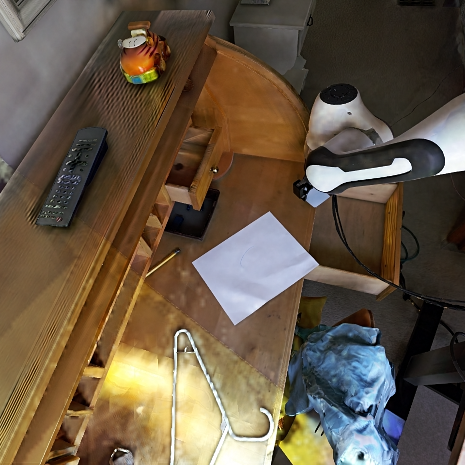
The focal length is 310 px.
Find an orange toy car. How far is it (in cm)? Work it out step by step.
Position in the image: (147, 53)
Endpoints: (141, 21), (147, 82)
Span in pixels = √((147 − 141)² + (82 − 21)²) = 61 px
Physical span ≈ 12.1 cm
Depth = focal length × physical span / span in pixels = 310 × 12.1 / 61 = 61.5 cm
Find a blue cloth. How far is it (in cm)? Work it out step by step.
Position in the image: (325, 379)
Endpoints: (289, 396), (395, 393)
Span in pixels = √((395 − 289)² + (396 − 393)²) = 106 px
Physical span ≈ 26.9 cm
Depth = focal length × physical span / span in pixels = 310 × 26.9 / 106 = 78.7 cm
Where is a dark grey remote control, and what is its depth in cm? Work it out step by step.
Position in the image: (70, 184)
Endpoints: (52, 226), (98, 126)
Span in pixels = √((98 − 52)² + (226 − 126)²) = 110 px
Physical span ≈ 19.2 cm
Depth = focal length × physical span / span in pixels = 310 × 19.2 / 110 = 54.1 cm
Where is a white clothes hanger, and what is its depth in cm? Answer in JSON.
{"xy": [225, 426], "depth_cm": 70.3}
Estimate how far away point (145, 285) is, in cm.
89.0
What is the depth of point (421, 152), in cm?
42.9
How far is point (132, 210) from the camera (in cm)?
55.7
